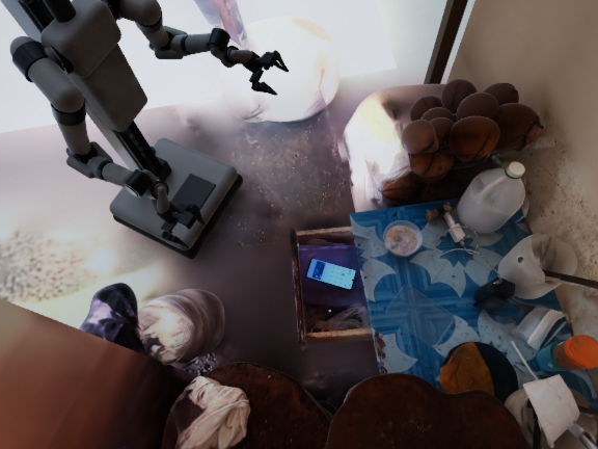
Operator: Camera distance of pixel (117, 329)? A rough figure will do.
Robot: About 4 ft
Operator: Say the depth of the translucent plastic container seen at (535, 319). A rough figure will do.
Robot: About 4 ft
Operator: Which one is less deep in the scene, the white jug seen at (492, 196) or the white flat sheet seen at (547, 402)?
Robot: The white flat sheet
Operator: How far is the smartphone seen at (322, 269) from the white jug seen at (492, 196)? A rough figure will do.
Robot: About 2 ft
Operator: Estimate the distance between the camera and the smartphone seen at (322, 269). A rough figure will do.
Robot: About 5 ft
